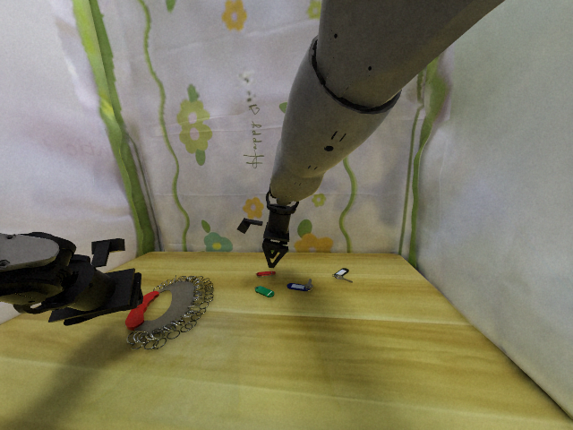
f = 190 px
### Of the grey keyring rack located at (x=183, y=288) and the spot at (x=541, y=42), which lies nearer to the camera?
The spot at (x=541, y=42)

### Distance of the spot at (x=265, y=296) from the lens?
46.1 cm

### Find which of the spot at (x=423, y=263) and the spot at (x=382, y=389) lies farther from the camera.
The spot at (x=423, y=263)

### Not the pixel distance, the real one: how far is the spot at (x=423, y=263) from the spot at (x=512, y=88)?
42.1 cm

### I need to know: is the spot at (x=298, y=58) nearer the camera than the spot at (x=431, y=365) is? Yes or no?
No

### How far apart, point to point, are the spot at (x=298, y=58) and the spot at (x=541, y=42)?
48.3 cm

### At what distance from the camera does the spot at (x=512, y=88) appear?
28.7 cm

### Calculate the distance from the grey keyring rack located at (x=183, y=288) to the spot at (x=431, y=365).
54.6 cm

